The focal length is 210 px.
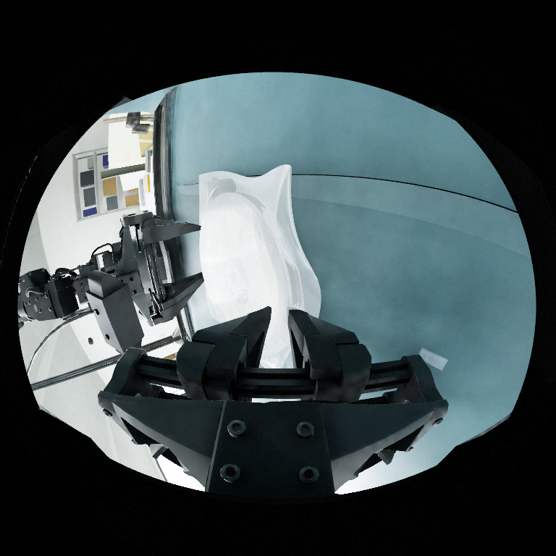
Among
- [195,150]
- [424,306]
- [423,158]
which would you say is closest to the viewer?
[423,158]

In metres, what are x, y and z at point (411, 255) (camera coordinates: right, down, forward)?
(0.067, -0.011, 0.091)

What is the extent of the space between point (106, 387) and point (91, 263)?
187 mm

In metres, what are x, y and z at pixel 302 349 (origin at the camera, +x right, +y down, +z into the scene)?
(0.012, 0.033, 0.093)

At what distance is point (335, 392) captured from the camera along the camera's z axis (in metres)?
0.074

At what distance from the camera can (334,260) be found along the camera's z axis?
130 millimetres

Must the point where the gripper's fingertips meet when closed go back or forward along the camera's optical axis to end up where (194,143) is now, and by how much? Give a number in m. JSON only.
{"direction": "forward", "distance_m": 0.086}

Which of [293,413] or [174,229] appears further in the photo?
[174,229]

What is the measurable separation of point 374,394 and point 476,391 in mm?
75

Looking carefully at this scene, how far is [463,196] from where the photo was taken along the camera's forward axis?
0.061 metres

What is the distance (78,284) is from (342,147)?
0.892 feet

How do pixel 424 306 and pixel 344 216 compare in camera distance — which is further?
pixel 344 216

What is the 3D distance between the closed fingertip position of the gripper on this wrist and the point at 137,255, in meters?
0.346

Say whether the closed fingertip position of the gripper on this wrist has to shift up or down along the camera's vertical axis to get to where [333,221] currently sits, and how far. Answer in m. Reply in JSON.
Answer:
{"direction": "up", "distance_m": 0.060}

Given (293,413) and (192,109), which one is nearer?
(293,413)

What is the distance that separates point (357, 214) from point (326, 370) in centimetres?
8.3

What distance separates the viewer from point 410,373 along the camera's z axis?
0.077 metres

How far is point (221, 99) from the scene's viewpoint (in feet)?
0.567

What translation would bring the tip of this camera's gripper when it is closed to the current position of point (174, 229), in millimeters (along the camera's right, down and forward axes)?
(-126, -85, 68)

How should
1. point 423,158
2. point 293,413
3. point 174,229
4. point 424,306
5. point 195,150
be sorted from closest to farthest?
point 293,413, point 423,158, point 424,306, point 174,229, point 195,150

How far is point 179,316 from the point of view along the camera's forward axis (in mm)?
624

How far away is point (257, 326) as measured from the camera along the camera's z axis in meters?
0.110

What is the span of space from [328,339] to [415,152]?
9.8 centimetres

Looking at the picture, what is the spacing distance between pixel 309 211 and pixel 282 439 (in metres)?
0.127

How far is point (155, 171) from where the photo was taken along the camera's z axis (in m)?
0.439

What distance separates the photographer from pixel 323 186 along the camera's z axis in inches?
4.71

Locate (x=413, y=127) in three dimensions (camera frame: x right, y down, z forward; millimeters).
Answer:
(65, -72, 68)
